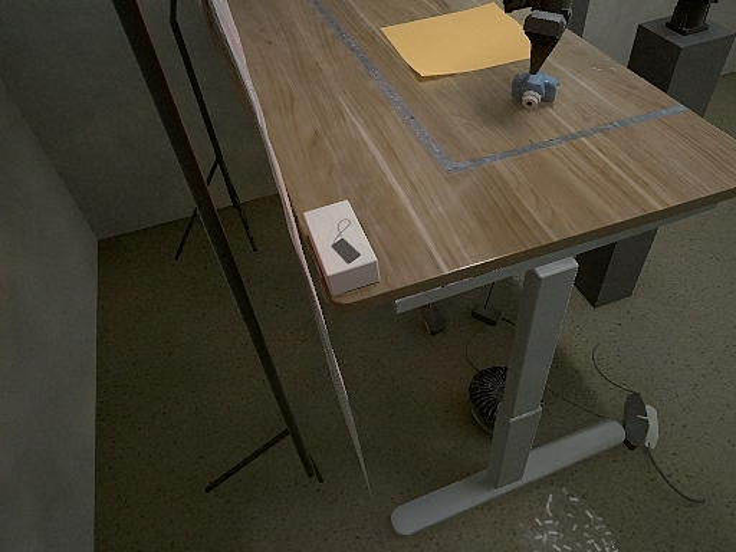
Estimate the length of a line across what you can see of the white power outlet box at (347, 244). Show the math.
Real size: about 7.4 cm
Edges: (316, 257), (366, 238)
Size in the image = sqrt((366 - 316)^2 + (257 - 238)^2) = 53 px
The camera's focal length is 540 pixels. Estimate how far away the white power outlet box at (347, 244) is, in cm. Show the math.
Distance = focal length * real size / size in the image = 540 * 7.4 / 53 = 75.4 cm
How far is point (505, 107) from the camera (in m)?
1.044
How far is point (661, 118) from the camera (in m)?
0.971
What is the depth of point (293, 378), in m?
1.694
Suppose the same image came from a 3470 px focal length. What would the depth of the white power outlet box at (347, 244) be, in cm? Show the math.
Distance = focal length * real size / size in the image = 3470 * 7.4 / 53 = 484.5 cm
